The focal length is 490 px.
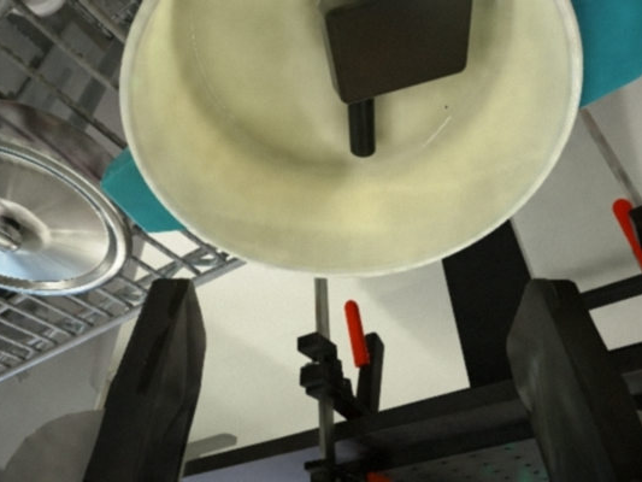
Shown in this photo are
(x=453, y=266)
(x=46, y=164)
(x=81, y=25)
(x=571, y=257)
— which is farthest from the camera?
(x=571, y=257)

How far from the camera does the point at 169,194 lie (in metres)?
0.155

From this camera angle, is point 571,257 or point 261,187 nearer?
point 261,187

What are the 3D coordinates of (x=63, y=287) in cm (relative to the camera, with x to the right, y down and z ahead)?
(-12.4, 2.2, 23.6)

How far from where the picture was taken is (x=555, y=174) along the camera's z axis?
1190 millimetres

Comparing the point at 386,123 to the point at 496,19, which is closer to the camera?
the point at 496,19

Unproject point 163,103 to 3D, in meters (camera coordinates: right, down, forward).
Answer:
(-0.051, -0.045, 0.159)

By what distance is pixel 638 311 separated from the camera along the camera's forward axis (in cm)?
165.5

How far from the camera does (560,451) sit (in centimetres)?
7.9

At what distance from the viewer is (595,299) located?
141.9 centimetres

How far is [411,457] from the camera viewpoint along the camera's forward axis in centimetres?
39.0

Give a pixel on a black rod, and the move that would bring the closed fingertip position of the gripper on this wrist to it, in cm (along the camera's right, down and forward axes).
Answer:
(358, 110), offset (0.7, -5.9, 8.3)

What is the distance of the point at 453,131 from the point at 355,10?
0.247 feet

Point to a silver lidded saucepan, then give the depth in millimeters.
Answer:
(78, 245), 215 millimeters

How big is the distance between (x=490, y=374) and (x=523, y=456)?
70mm

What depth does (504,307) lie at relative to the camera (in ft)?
1.488

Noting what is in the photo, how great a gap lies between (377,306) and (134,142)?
59.86 inches

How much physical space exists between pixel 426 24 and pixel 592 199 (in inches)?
50.65

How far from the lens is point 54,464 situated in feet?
0.215
